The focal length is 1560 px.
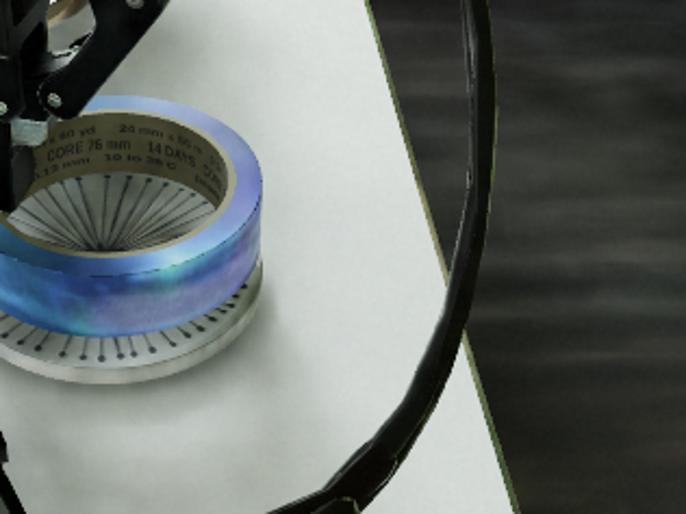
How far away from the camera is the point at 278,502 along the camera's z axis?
1.496 feet

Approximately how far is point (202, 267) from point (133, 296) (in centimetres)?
2.3

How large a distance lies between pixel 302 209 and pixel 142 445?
5.04 inches

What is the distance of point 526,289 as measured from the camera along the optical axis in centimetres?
86.6

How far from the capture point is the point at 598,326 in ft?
2.781

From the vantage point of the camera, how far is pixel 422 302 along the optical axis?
529 mm

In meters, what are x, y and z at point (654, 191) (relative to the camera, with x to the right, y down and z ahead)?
(0.186, -0.039, 0.945)

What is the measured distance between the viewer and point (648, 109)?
3.322ft

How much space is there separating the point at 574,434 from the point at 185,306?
1.163 ft

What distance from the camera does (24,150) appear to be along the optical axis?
1.639 feet

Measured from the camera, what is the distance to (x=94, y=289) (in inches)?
18.16

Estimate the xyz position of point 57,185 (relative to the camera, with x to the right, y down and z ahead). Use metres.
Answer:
(-0.101, -0.025, 0.548)

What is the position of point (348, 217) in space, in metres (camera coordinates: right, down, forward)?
(0.002, -0.014, 0.561)

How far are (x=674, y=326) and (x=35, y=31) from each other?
0.476 metres

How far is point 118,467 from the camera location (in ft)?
1.513

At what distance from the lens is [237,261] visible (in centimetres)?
48.6

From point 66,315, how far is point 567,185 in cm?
52.6

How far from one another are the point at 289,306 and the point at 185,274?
0.202ft
